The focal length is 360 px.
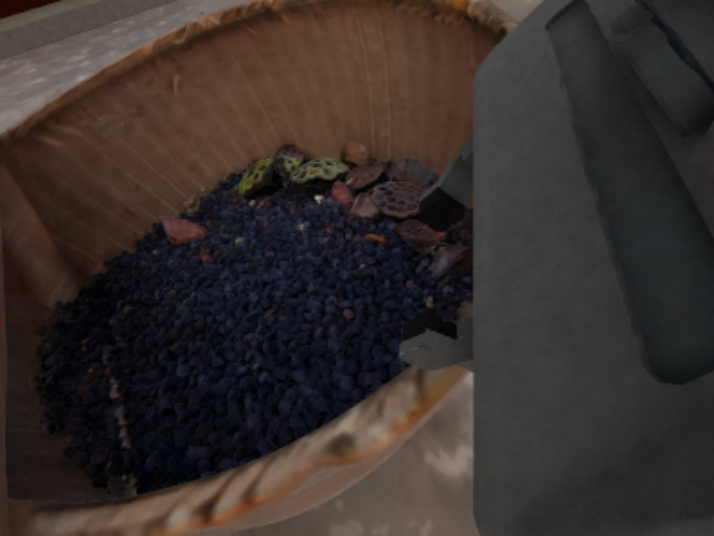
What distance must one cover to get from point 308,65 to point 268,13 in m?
0.101

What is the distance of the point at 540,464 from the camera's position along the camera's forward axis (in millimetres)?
66

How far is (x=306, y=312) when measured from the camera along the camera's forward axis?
0.469 m

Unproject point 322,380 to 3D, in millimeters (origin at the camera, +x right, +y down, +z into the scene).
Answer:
(-35, 116, 397)

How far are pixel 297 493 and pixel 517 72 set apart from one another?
244 millimetres

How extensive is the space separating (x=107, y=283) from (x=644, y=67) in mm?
704

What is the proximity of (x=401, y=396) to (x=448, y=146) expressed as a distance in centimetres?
49.8

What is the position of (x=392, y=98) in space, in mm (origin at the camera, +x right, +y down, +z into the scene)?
(64, -297, 596)

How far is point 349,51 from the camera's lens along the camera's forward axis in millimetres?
583

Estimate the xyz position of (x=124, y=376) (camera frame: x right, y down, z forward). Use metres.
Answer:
(-0.275, 0.125, 0.452)

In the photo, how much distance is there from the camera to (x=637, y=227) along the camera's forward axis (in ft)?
0.233

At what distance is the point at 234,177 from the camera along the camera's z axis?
74.5 cm

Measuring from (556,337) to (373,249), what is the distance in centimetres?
47.8

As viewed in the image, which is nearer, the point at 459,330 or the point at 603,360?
the point at 603,360

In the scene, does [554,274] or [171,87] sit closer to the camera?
[554,274]

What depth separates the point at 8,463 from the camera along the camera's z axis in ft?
1.086

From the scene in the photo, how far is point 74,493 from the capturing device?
33.0 cm

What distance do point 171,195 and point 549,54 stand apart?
0.706 meters

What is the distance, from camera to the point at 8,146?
0.494 metres

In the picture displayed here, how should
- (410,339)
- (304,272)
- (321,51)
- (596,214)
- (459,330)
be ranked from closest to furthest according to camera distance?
(596,214), (459,330), (410,339), (304,272), (321,51)

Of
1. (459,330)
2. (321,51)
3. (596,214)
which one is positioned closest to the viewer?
(596,214)

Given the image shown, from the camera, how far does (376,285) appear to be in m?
0.488
